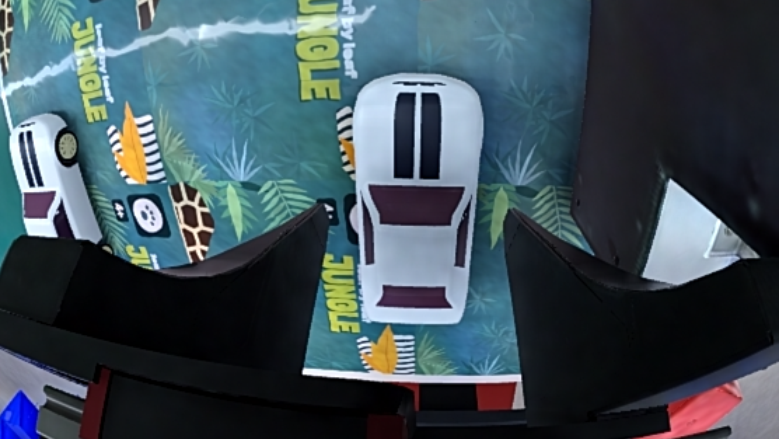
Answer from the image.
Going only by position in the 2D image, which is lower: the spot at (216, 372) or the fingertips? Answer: The spot at (216, 372).
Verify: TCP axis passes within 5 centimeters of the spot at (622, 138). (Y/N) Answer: N.
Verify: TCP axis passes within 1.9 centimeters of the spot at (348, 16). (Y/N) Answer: N.
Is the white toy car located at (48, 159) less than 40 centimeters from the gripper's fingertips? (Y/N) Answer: Y.
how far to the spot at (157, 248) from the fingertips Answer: Approximately 18.3 centimeters.
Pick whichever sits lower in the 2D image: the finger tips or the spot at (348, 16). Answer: The finger tips.
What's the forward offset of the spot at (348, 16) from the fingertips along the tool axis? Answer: Approximately 7.3 centimeters.
